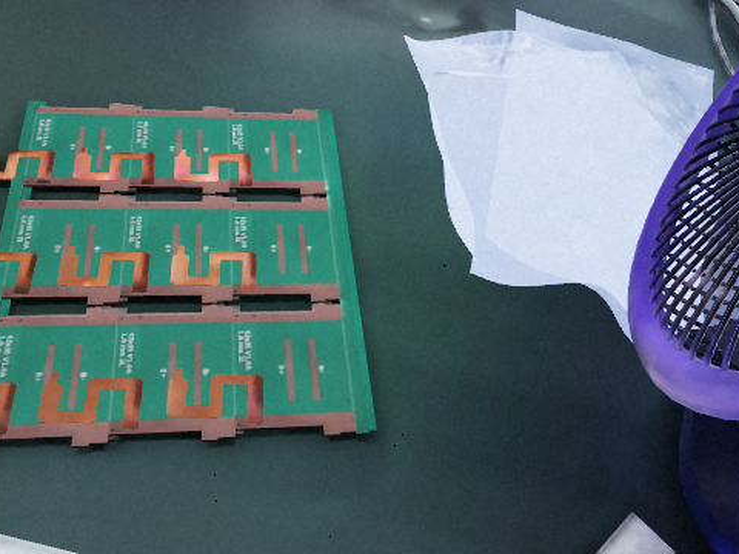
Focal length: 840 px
Where along the depth axis is the green panel @ <6, 388>, counting from the camera? Answer: 24.3 centimetres from the camera.
Please identify which of the point at <348, 396> and the point at <107, 54> is nearest the camera. Answer: Going with the point at <348, 396>.
How far are the point at <348, 396> and the green panel @ <6, 388> from each other? Answer: Roughly 10.0 centimetres.
Tell me: the point at <22, 142> or the point at <273, 388>, which is nearer the camera? Answer: The point at <273, 388> is the nearer one.
i need the depth for the point at <721, 259> Answer: Maybe 17.4 centimetres.
what depth is the point at <284, 547> at Answer: Roughly 22.8 centimetres.
What's the distance to the point at <571, 493> from the camera position? Answer: Roughly 25.0 centimetres from the viewpoint.
How far would I have to move to get from the point at <721, 259> to the point at <107, 54> in a straight line? Answer: Best guess: 27.1 centimetres.
